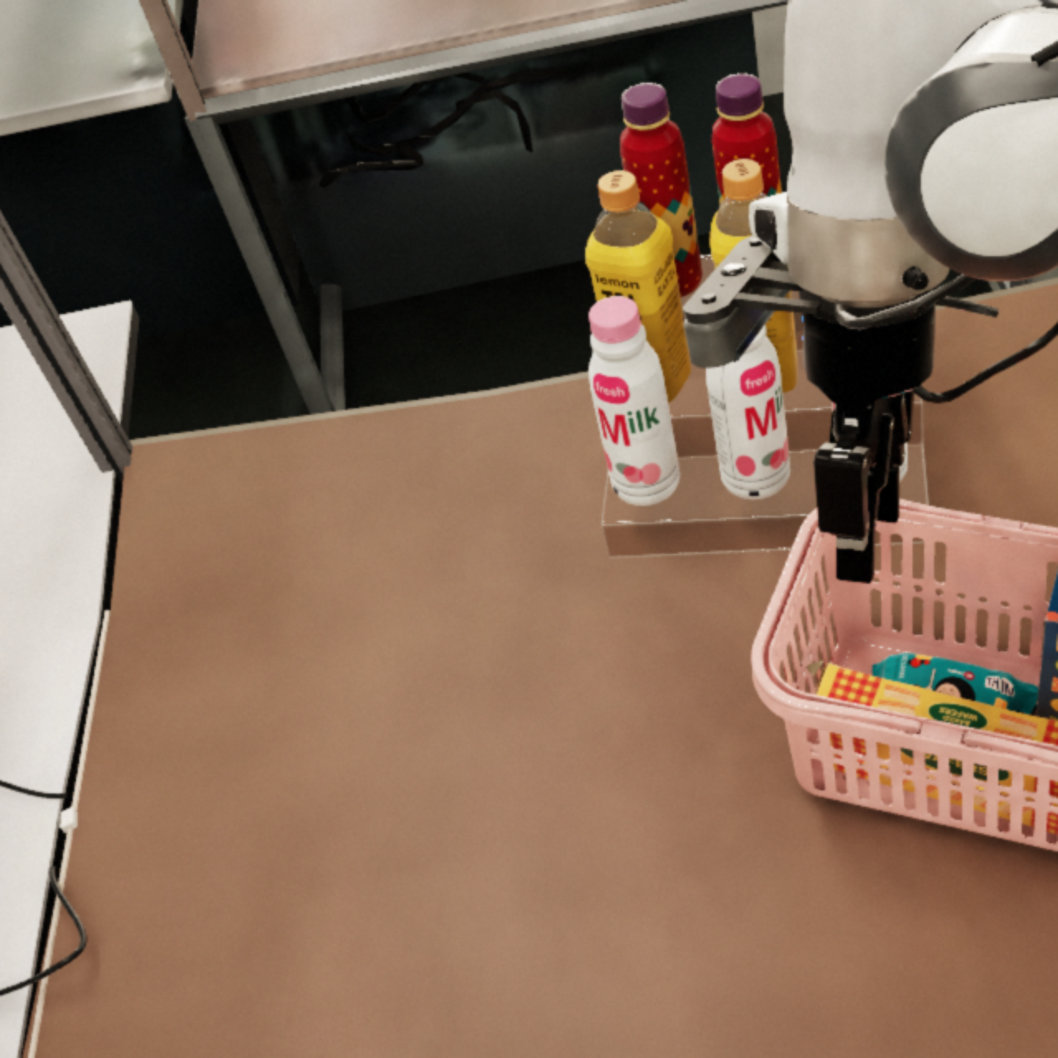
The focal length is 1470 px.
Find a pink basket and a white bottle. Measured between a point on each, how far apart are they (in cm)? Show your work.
Pink basket: pixel (996, 569), depth ≈ 109.5 cm
White bottle: pixel (629, 389), depth ≈ 118.4 cm
Gap across the image ≈ 31.2 cm
Depth gap = 118.4 − 109.5 = 8.9 cm
Straight-line distance = √(gap across the image² + depth gap²) = √(31.2² + 8.9²) = 32.4 cm
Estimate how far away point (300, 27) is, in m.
2.065
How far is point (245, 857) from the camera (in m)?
1.131
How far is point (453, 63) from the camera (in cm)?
200.0
